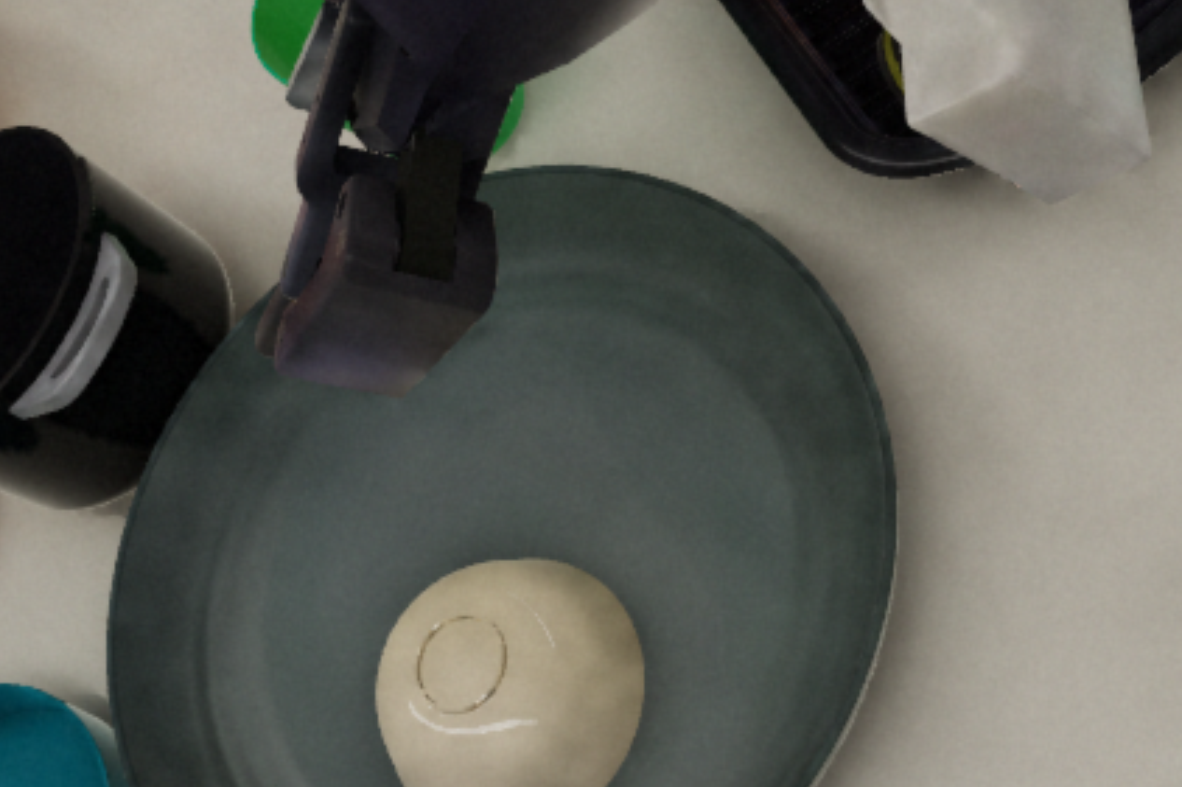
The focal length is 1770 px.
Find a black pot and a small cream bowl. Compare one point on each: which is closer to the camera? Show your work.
Black pot: at (7, 273), depth ≈ 64.2 cm
Small cream bowl: at (530, 732), depth ≈ 47.4 cm
Comparison: 47.4 < 64.2
Closer to the camera: small cream bowl
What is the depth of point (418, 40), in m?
0.299
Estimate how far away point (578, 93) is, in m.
0.621
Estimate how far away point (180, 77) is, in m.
0.707
